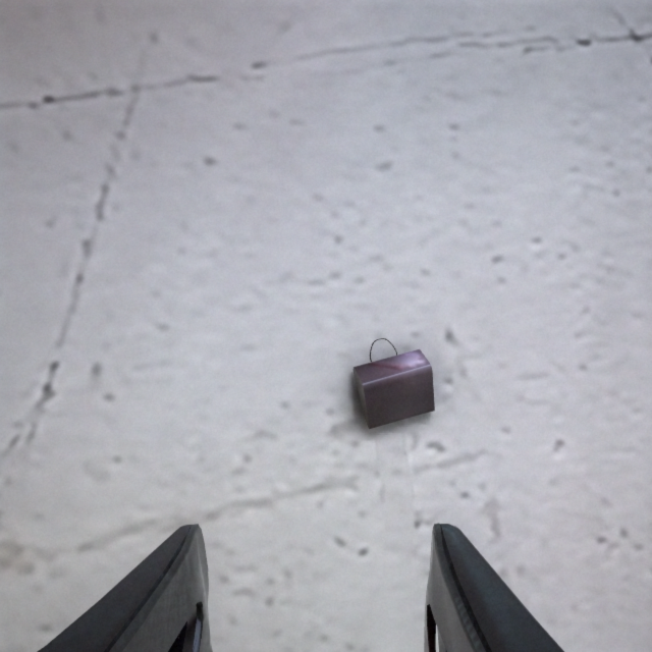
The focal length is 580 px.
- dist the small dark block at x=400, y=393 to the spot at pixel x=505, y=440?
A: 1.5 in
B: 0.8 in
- A
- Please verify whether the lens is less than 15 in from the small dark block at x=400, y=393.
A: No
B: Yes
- B
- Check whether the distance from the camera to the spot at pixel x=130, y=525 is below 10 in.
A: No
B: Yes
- B
